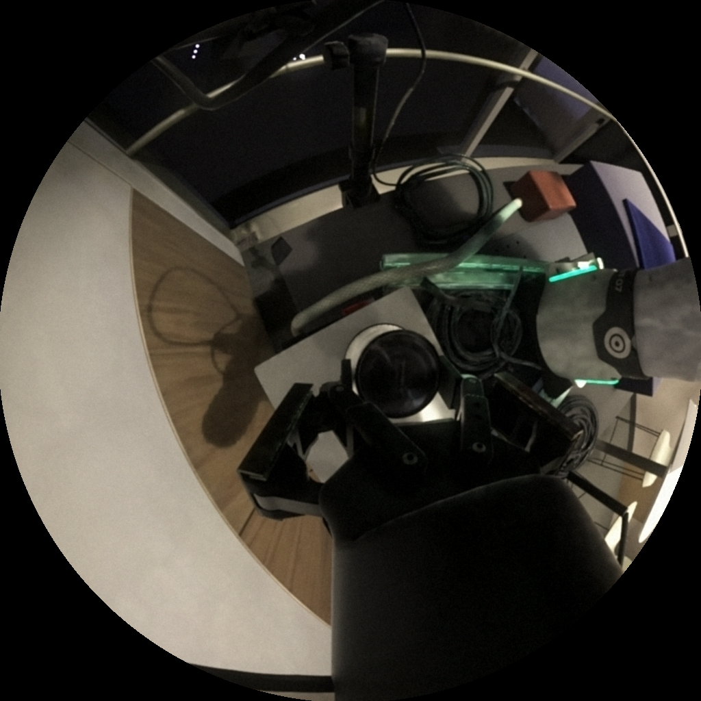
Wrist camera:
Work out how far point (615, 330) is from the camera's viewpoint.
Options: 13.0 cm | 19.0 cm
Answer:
13.0 cm
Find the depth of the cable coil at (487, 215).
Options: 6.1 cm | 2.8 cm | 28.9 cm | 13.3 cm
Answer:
28.9 cm
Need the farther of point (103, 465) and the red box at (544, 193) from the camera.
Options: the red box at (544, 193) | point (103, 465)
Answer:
the red box at (544, 193)
